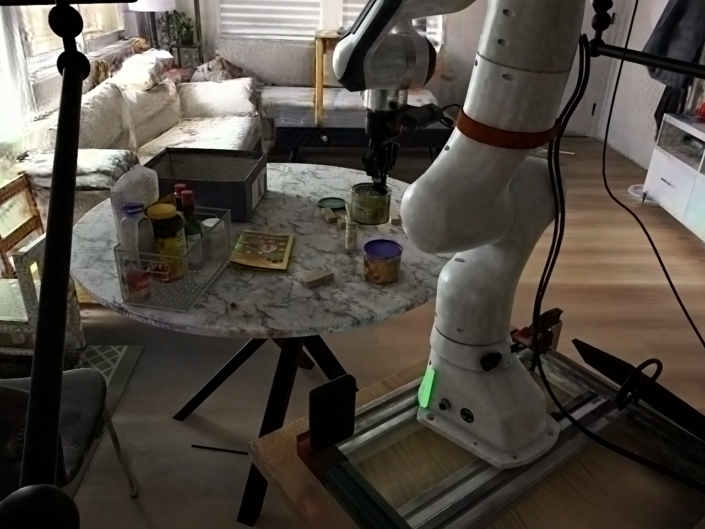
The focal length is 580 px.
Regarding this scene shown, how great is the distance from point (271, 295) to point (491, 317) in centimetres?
56.5

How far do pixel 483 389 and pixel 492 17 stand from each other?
486mm

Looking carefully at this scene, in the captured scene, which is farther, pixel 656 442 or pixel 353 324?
pixel 353 324

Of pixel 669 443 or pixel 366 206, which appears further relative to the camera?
pixel 366 206

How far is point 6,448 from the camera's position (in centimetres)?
97.7

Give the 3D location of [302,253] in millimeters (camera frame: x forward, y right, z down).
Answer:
(1426, -123, -28)

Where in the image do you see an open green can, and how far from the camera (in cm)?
(369, 204), 119.4 cm

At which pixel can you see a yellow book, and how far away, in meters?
[270,246], 1.434 meters

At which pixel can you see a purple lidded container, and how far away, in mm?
[375,248], 1310 mm

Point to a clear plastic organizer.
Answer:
(179, 281)

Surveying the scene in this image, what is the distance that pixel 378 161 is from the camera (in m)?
1.215

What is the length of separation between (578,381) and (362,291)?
474 millimetres

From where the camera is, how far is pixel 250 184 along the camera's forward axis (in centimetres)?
158.1

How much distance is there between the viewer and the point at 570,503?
0.823 metres

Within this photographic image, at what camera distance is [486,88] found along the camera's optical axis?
0.671 m

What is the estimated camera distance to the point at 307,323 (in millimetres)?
1154

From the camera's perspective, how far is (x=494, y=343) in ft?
2.742

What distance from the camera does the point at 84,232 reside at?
1.487 metres

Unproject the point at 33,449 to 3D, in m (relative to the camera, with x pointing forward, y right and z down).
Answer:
(0.407, -0.222, 0.129)

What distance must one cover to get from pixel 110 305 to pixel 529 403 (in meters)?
0.840

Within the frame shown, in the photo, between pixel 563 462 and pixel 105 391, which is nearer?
pixel 563 462
